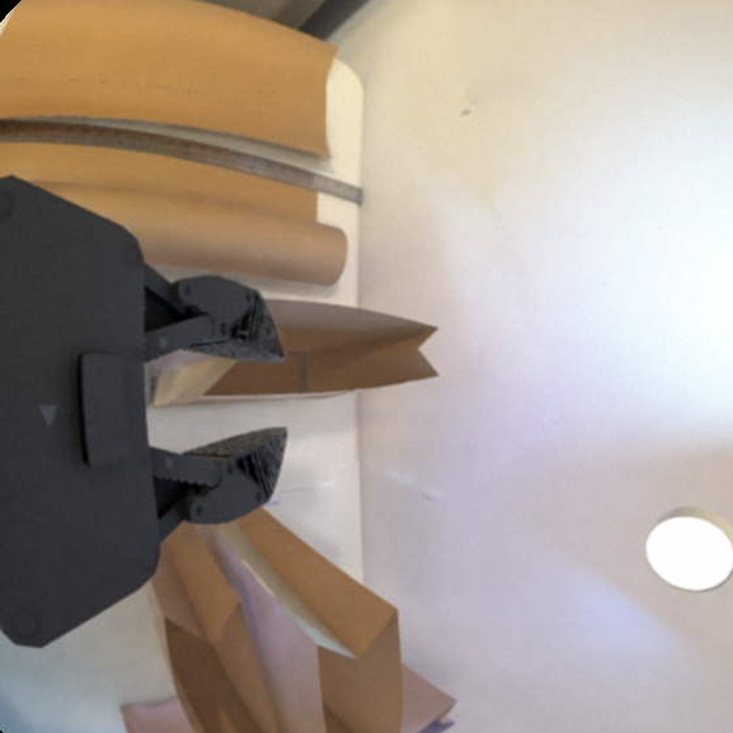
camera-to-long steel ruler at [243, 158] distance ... 46.3 centimeters
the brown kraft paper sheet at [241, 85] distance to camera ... 44.6 centimeters
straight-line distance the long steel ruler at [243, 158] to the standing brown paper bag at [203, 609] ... 54.6 centimeters
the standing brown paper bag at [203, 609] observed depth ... 20.7 centimeters
